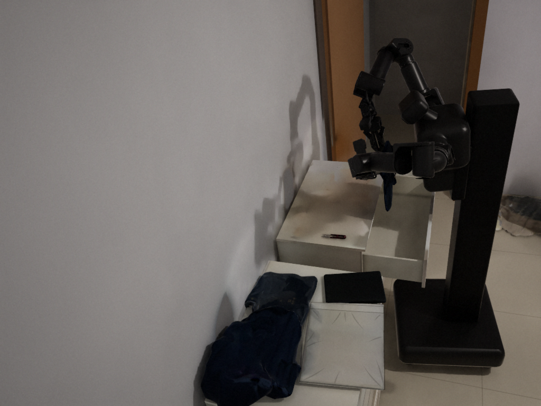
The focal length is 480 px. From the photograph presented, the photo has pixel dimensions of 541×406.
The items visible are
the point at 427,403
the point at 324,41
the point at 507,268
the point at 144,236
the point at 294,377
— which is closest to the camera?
the point at 144,236

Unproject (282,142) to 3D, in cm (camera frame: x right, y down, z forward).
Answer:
(6.2, -30.1, 237.3)

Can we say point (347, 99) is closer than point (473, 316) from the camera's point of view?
No

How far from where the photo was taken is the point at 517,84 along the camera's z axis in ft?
10.84

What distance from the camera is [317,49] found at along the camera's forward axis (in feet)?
9.26

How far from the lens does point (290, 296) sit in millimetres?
2065

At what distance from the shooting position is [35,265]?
37.64 inches

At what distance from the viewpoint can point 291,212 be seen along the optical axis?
2.49 m

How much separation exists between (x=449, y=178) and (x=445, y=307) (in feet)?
3.17

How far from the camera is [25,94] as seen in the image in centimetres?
89.7

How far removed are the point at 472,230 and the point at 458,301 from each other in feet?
1.71

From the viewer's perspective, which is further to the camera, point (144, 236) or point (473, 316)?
point (473, 316)

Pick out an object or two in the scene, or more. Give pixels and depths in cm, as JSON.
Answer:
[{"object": "black rectangular slab", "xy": [372, 288], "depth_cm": 206.2}]

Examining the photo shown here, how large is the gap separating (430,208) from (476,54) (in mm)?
1473

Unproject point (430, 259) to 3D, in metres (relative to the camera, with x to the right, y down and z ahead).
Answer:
(1.183, 0.415, 3.519)

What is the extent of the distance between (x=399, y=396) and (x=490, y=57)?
2293 mm

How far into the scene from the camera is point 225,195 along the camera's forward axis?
1.78 meters

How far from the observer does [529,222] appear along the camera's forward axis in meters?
3.54
